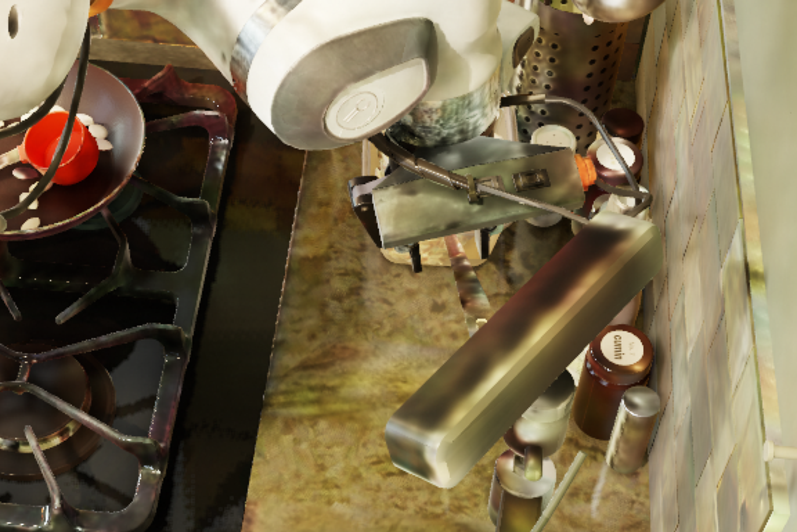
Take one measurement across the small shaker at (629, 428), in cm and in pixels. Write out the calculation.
True size ≈ 2.7 cm
Edges: (614, 423), (650, 435)
Size in the image = √((650 - 614)² + (435 - 423)²) = 38 px
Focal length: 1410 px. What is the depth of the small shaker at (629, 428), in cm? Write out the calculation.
Distance = focal length × true size / size in the image = 1410 × 2.7 / 38 = 100.2 cm
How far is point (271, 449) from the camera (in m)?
1.074
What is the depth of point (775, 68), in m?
0.828
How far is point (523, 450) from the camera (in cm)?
68.9
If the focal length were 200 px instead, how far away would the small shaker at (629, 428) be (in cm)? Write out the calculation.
Distance = focal length × true size / size in the image = 200 × 2.7 / 38 = 14.2 cm
